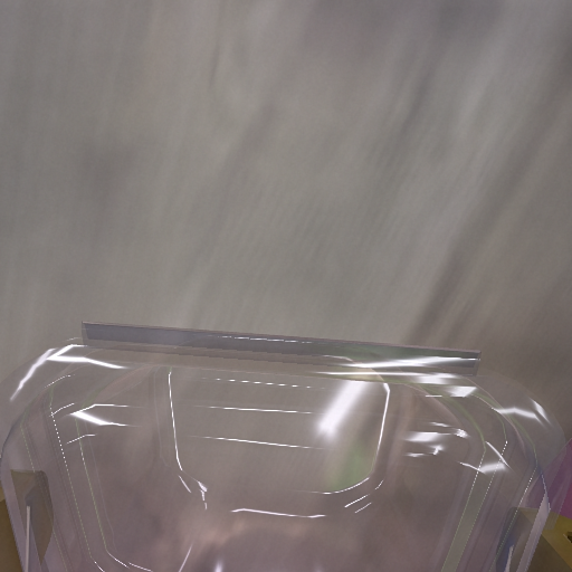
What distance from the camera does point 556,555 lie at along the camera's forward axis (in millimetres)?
77

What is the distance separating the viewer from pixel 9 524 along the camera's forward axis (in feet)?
0.275

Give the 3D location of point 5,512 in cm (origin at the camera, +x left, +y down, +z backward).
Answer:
(3.9, 3.2, -8.2)

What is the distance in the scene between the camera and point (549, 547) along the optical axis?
0.079 meters

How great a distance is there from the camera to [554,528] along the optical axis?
8.3 centimetres

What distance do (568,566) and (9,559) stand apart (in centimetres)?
7.6

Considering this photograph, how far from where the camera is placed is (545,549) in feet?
0.262

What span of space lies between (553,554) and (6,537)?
75mm

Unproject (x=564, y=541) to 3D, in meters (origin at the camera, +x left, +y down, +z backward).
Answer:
(-0.038, 0.035, -0.080)

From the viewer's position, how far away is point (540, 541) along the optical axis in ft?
0.268

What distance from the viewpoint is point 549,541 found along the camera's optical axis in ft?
0.261

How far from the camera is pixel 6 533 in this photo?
0.083 meters

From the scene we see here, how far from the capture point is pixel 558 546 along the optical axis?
78 mm

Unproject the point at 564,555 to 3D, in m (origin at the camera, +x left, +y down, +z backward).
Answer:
(-0.036, 0.035, -0.076)
